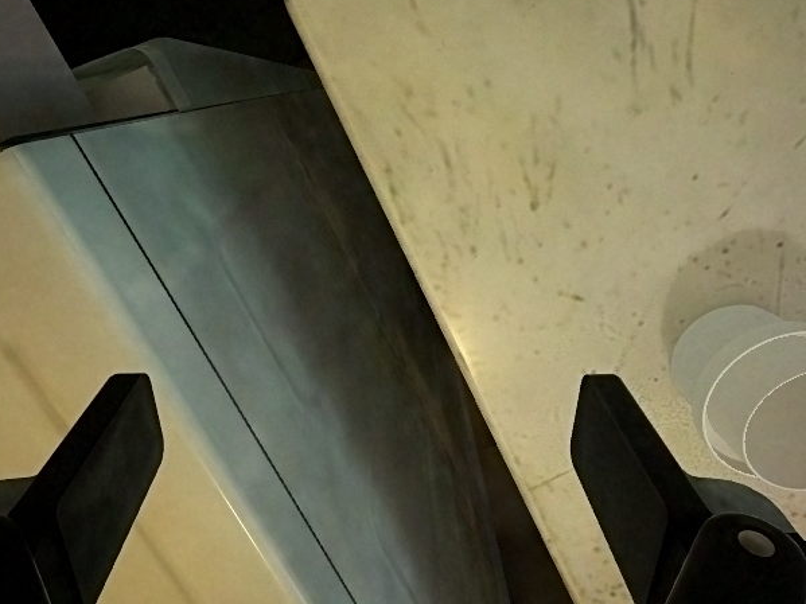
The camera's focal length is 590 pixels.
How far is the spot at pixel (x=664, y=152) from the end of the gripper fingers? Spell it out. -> Two hundred two millimetres
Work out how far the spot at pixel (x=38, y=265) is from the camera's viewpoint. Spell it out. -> Two hundred one millimetres
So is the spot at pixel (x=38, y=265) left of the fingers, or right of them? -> Left
